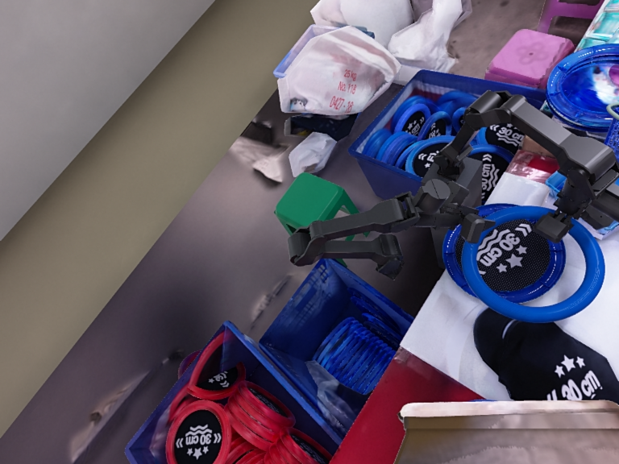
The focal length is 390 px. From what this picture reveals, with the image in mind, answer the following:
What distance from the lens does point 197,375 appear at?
1672 mm

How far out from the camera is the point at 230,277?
2.315 m

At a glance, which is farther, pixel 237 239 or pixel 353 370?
pixel 237 239

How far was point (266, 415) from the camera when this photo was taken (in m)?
1.574

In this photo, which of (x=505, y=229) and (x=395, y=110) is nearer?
(x=505, y=229)

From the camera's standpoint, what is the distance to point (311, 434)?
1745mm

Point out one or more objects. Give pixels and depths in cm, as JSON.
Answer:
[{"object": "flat blue ring", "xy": [593, 118], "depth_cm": 111.0}, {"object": "white sack", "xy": [349, 65], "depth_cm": 208.6}]

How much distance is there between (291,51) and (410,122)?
95.8 cm

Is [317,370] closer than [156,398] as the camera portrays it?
Yes

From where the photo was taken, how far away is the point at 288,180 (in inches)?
98.51

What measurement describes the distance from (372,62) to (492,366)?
163.1cm

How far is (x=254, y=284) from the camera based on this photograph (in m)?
2.230

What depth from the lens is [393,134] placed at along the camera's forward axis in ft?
6.701

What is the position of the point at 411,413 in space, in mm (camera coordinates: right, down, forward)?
(165, 294, 625)

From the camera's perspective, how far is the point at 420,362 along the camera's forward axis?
1028mm

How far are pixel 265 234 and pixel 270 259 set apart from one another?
7.31 inches

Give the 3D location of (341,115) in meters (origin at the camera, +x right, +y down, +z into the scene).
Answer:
(0.191, -0.699, 2.317)

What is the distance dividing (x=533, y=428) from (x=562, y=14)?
7.868 feet
